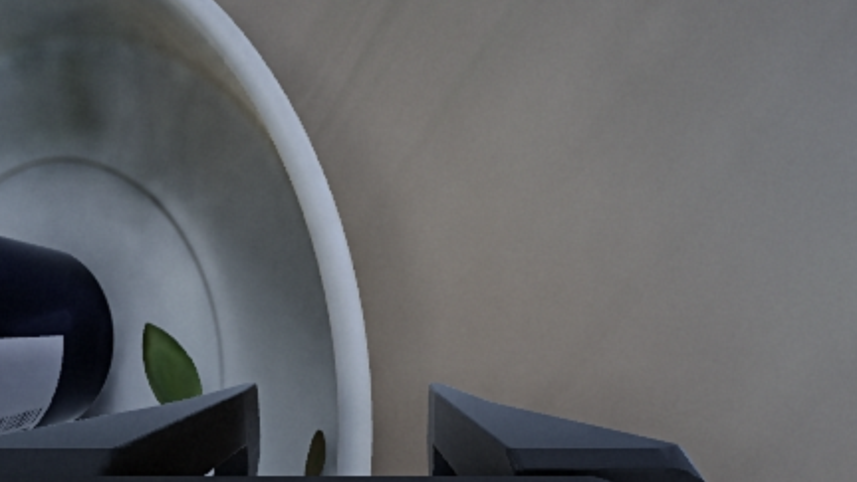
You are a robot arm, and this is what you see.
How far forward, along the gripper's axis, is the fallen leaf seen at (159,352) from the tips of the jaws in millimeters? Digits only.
103

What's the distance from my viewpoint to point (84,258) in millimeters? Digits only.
285

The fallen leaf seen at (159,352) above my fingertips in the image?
yes

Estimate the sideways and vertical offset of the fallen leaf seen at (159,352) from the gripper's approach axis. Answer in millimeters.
left: 65; down: 33

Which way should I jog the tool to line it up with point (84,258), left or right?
left

